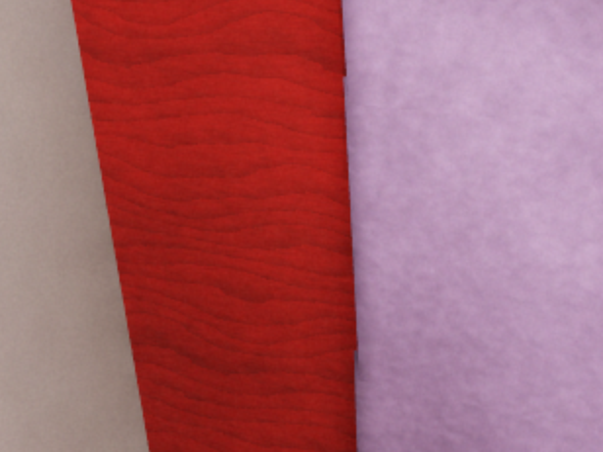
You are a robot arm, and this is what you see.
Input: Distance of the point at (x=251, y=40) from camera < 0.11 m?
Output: Nope.
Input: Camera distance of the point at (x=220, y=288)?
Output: 0.306 m.
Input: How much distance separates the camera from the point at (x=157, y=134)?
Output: 0.298 m.
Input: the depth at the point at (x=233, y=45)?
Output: 0.279 m.
